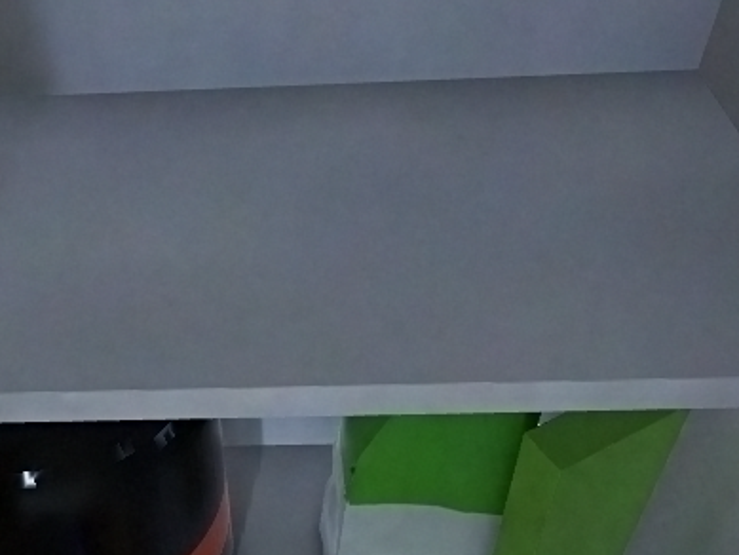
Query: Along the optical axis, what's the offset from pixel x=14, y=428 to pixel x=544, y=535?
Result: roughly 6.3 centimeters
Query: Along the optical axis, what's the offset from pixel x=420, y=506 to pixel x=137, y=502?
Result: roughly -7.3 centimeters
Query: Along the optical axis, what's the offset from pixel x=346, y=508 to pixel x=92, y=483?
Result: roughly -9.4 centimeters
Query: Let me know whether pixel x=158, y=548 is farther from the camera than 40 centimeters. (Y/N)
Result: Y
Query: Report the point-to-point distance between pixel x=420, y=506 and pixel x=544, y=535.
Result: roughly 7.6 centimeters
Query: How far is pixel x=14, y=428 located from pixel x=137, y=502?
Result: roughly 7.8 centimeters
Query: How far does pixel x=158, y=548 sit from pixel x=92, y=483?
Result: roughly 8.3 centimeters
